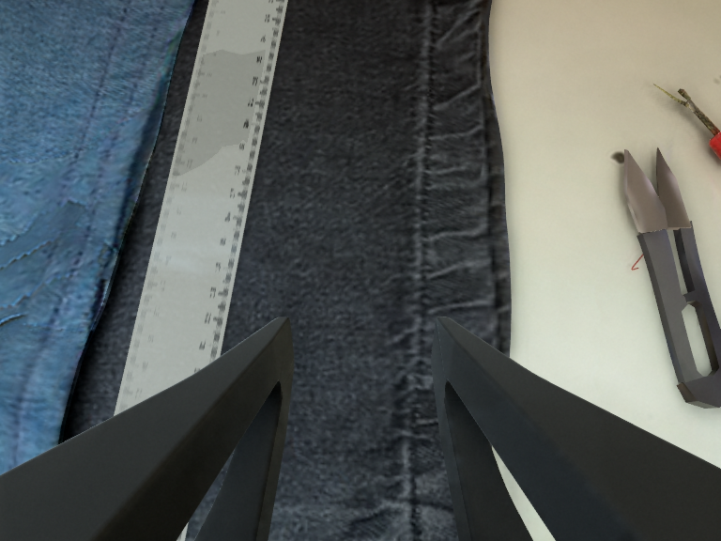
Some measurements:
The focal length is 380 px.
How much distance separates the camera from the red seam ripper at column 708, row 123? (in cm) roughly 16.3 cm
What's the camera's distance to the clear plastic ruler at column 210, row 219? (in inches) roughly 5.9 in
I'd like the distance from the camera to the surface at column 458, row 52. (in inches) roughly 6.6 in
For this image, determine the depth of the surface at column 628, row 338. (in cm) roughly 15.3 cm
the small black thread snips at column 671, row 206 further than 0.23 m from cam no
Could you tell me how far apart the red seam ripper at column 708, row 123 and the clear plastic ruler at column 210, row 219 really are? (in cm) roughly 21.2 cm
